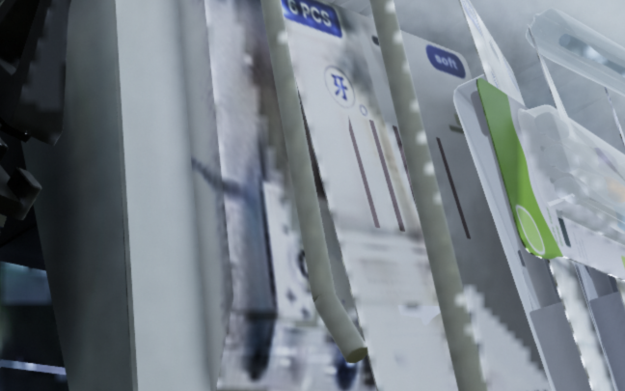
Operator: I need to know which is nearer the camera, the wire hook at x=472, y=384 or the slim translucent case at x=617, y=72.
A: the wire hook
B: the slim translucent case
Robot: A
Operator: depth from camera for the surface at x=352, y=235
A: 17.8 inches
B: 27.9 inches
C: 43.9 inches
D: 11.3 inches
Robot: A
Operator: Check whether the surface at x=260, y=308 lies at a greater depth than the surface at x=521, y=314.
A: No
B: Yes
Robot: A
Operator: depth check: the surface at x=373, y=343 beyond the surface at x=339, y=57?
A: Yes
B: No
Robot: B
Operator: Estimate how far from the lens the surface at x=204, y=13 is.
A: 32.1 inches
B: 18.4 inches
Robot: B
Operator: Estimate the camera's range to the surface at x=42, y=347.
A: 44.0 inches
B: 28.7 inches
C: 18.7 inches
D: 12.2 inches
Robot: C
